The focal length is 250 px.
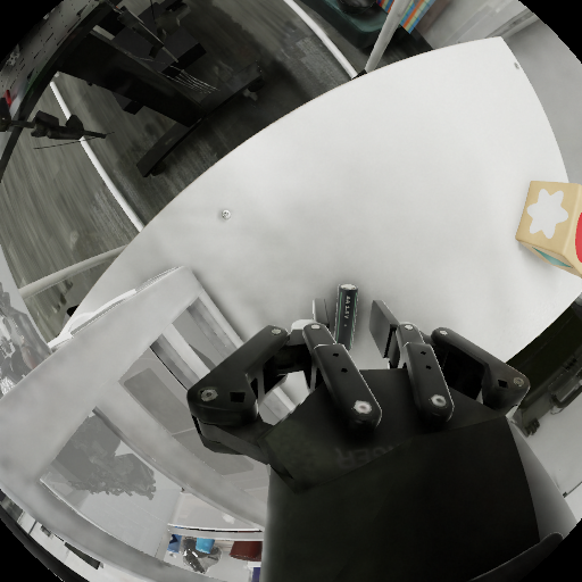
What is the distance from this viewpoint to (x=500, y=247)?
0.159 m

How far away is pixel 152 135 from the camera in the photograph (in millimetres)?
864

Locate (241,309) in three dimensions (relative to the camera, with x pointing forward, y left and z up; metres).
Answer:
(0.190, 0.037, -0.014)

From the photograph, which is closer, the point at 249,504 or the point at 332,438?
the point at 332,438

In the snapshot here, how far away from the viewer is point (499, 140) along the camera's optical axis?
12.8 centimetres

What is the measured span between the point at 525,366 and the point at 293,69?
140.9cm

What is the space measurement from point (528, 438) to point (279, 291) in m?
1.097

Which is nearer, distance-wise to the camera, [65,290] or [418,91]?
[418,91]

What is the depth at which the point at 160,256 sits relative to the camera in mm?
178

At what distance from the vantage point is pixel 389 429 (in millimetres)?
63

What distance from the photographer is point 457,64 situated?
11.0 cm

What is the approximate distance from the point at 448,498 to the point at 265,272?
0.545 ft

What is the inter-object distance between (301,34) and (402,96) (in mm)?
1090

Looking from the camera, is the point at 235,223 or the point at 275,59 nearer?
the point at 235,223

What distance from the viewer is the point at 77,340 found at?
0.245ft

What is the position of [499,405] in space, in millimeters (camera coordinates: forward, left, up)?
(68, -80, -44)

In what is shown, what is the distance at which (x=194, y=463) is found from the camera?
93mm

